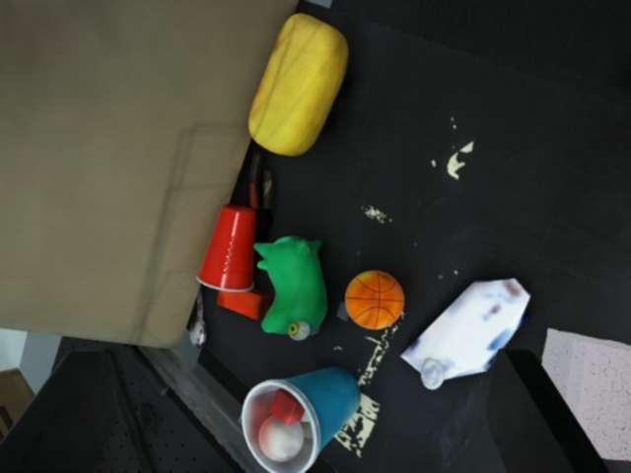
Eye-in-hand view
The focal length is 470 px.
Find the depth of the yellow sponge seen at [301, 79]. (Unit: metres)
0.495

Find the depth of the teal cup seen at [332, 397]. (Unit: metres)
0.498

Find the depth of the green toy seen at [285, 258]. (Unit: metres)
0.537

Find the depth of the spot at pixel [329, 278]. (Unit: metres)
0.579

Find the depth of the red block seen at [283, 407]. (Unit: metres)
0.460

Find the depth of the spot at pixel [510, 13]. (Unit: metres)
1.139

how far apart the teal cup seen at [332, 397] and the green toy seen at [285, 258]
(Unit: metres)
0.159

